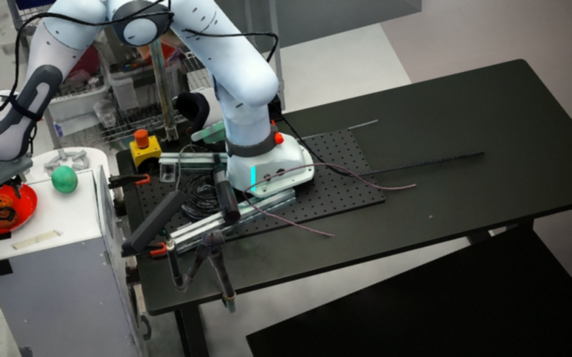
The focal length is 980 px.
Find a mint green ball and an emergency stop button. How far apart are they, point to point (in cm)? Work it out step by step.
Mint green ball: pixel (65, 178), depth ~ 240.7 cm
Emergency stop button: pixel (142, 152), depth ~ 261.6 cm
Difference across the image ~ 17.1 cm
Depth difference = 261.6 - 240.7 = 20.9 cm
Total distance = sqrt(difference across the image**2 + depth difference**2) = sqrt(17.1**2 + 20.9**2) = 27.0 cm
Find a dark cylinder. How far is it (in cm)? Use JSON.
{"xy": [232, 216], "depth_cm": 239.3}
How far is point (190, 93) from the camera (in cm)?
264.5
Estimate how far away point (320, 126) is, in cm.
272.8
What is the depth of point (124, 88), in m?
3.693
